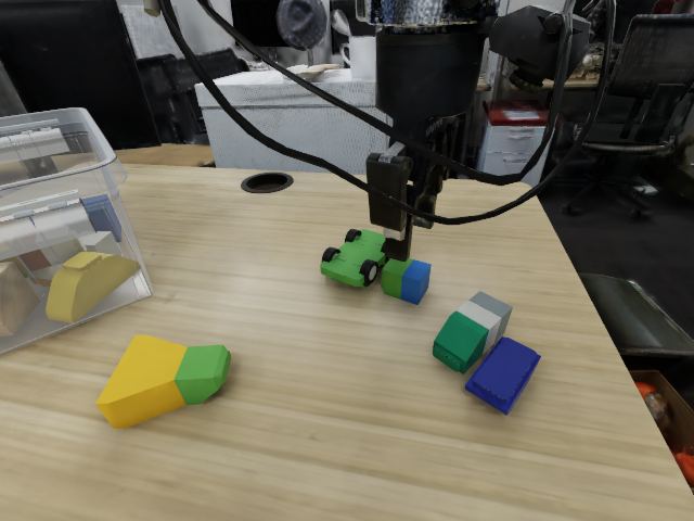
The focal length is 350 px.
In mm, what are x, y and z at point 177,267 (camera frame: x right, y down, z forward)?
(-208, 9, 435)

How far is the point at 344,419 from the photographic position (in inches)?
10.46

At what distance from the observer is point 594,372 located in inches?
11.48

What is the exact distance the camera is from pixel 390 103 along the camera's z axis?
0.828 ft

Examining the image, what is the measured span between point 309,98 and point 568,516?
0.86 m

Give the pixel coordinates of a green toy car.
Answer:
(358,245)

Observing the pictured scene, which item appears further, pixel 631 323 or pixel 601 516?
pixel 631 323

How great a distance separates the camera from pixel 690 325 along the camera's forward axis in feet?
4.99

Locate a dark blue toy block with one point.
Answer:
(490, 386)

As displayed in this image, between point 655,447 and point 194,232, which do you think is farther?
point 194,232

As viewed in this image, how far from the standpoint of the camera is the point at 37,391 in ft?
0.97

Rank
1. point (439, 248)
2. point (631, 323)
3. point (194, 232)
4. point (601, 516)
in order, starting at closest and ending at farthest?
point (601, 516) < point (439, 248) < point (194, 232) < point (631, 323)

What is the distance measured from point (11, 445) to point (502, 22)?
41.9 centimetres

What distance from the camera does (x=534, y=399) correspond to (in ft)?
0.90

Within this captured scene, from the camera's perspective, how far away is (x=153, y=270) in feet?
1.41

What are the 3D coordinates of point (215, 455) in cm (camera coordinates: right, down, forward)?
(-9.2, 13.6, 24.7)

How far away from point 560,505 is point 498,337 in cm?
13.1

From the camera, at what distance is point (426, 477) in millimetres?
231

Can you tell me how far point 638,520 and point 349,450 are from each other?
6.87 inches
